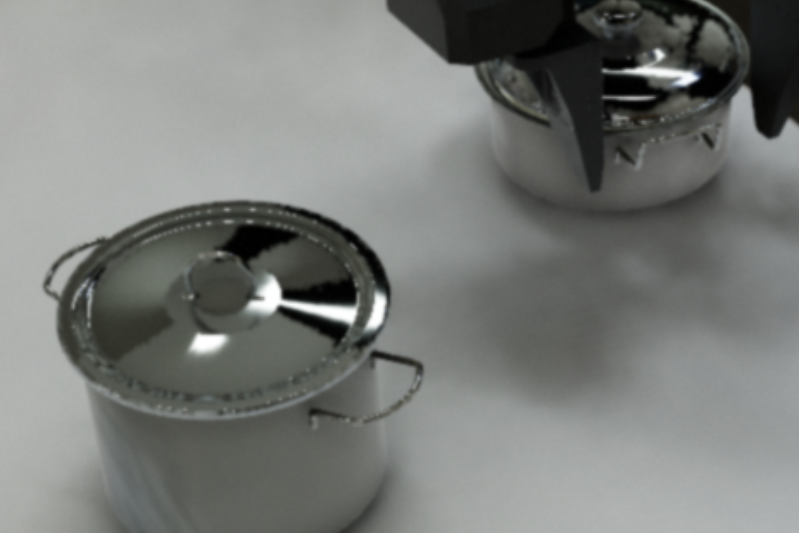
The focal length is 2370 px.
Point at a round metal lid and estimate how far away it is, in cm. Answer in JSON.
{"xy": [202, 344], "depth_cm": 69.8}
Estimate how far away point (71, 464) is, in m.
0.763
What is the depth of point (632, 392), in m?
0.783
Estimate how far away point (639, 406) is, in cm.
77.8
